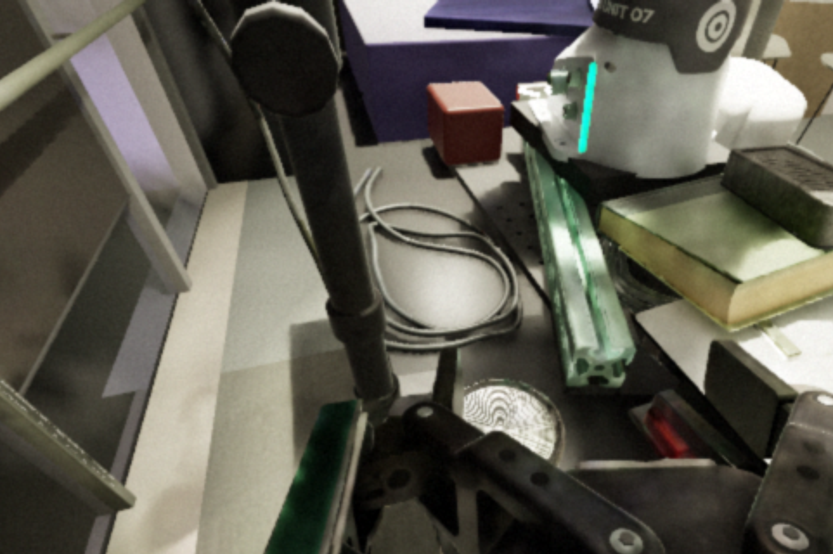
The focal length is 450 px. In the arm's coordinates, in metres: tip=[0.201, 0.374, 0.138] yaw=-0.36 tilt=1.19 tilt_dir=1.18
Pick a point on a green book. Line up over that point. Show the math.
Green book: at (707, 257)
Where the gripper would land: (554, 435)
Error right in the image ≈ 0.108 m
Error up in the image ≈ 0.111 m
Image right, in the arm's axes = (cos(yaw), sin(yaw)) = (cos(-0.36), sin(-0.36)) = (0.936, -0.352)
Image up, in the arm's axes = (-sin(yaw), cos(yaw)) = (0.352, 0.936)
Move = error right × image right + error up × image up = 0.108 × (0.936, -0.352) + 0.111 × (0.352, 0.936) = (0.140, 0.066) m
New position = tip + move = (0.201, 0.374) + (0.140, 0.066) = (0.341, 0.440) m
Length of the move = √(0.140² + 0.066²) = 0.155 m
Already lined up (within 0.02 m)? 0.155 ≥ 0.02, so no
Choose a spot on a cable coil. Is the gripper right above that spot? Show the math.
Cable coil: at (425, 333)
Where the gripper would land: (554, 435)
Error right in the image ≈ -0.074 m
Error up in the image ≈ 0.122 m
Image right, in the arm's axes = (cos(yaw), sin(yaw)) = (cos(-0.36), sin(-0.36)) = (0.936, -0.352)
Image up, in the arm's axes = (-sin(yaw), cos(yaw)) = (0.352, 0.936)
Move = error right × image right + error up × image up = -0.074 × (0.936, -0.352) + 0.122 × (0.352, 0.936) = (-0.026, 0.140) m
New position = tip + move = (0.201, 0.374) + (-0.026, 0.140) = (0.175, 0.514) m
Length of the move = √((-0.026)² + 0.140²) = 0.142 m
Lined up (within 0.02 m)? 0.142 ≥ 0.02, so no
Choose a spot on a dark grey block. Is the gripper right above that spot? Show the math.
Dark grey block: at (828, 199)
Where the gripper would land: (554, 435)
Error right in the image ≈ 0.177 m
Error up in the image ≈ 0.126 m
Image right, in the arm's axes = (cos(yaw), sin(yaw)) = (cos(-0.36), sin(-0.36)) = (0.936, -0.352)
Image up, in the arm's axes = (-sin(yaw), cos(yaw)) = (0.352, 0.936)
Move = error right × image right + error up × image up = 0.177 × (0.936, -0.352) + 0.126 × (0.352, 0.936) = (0.210, 0.056) m
New position = tip + move = (0.201, 0.374) + (0.210, 0.056) = (0.411, 0.430) m
Length of the move = √(0.210² + 0.056²) = 0.217 m
Lined up (within 0.02 m)? 0.217 ≥ 0.02, so no
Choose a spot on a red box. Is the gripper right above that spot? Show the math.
Red box: at (468, 109)
Where the gripper would land: (554, 435)
Error right in the image ≈ -0.044 m
Error up in the image ≈ 0.409 m
Image right, in the arm's axes = (cos(yaw), sin(yaw)) = (cos(-0.36), sin(-0.36)) = (0.936, -0.352)
Image up, in the arm's axes = (-sin(yaw), cos(yaw)) = (0.352, 0.936)
Move = error right × image right + error up × image up = -0.044 × (0.936, -0.352) + 0.409 × (0.352, 0.936) = (0.103, 0.398) m
New position = tip + move = (0.201, 0.374) + (0.103, 0.398) = (0.304, 0.772) m
Length of the move = √(0.103² + 0.398²) = 0.411 m
Lined up (within 0.02 m)? 0.411 ≥ 0.02, so no
